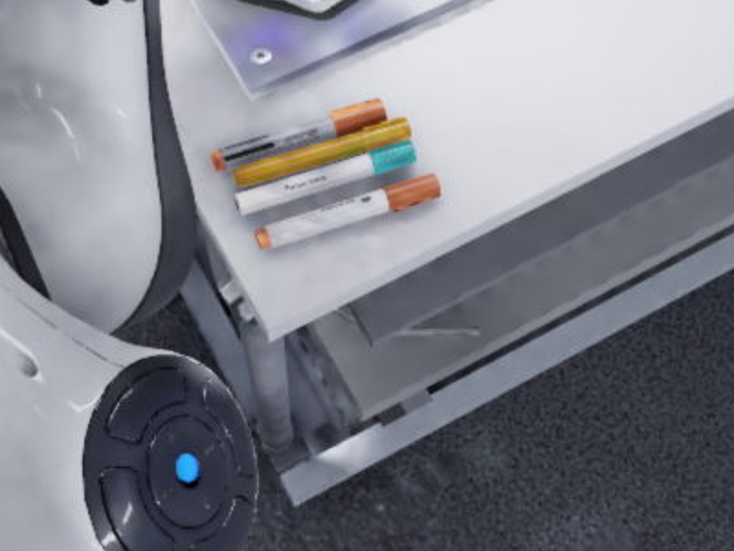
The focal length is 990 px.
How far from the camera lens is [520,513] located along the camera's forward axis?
1407mm

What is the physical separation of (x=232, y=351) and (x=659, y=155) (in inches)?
26.11

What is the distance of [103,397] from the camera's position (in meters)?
0.263

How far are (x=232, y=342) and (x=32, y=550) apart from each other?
114.7cm

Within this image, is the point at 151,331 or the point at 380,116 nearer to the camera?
the point at 380,116

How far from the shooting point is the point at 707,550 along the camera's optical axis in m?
1.398

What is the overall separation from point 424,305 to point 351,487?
0.566 metres

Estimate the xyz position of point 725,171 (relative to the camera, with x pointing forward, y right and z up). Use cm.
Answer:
(126.5, 44.9, 12.9)

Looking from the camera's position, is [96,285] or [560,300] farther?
[560,300]

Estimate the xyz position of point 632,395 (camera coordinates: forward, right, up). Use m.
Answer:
(1.486, 0.394, -0.179)

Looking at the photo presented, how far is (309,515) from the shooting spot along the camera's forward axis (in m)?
1.391

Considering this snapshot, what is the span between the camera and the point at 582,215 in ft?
3.167

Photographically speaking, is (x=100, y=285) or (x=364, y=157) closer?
(x=100, y=285)

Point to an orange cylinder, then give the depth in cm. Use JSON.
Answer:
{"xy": [329, 151], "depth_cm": 74.7}

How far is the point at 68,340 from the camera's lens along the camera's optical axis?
0.275 metres

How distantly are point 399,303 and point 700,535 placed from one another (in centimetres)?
73.8

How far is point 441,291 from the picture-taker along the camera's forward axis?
0.928 meters

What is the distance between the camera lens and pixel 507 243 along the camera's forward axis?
0.950m
